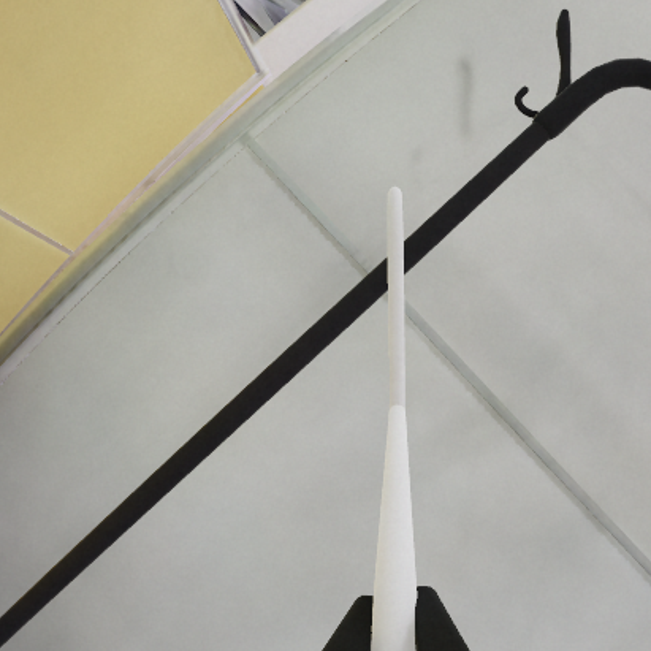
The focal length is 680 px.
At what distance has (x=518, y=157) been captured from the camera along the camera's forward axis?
47.2cm

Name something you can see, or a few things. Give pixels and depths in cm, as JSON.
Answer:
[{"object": "black clothes rack", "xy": [167, 472], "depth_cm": 47.8}]

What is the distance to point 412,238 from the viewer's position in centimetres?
47.6

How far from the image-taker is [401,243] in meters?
0.267

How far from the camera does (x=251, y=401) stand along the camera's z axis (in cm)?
47.7

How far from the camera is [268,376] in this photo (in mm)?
477

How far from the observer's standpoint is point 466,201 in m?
0.473

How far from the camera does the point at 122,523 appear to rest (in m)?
0.480

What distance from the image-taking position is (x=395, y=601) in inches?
3.78
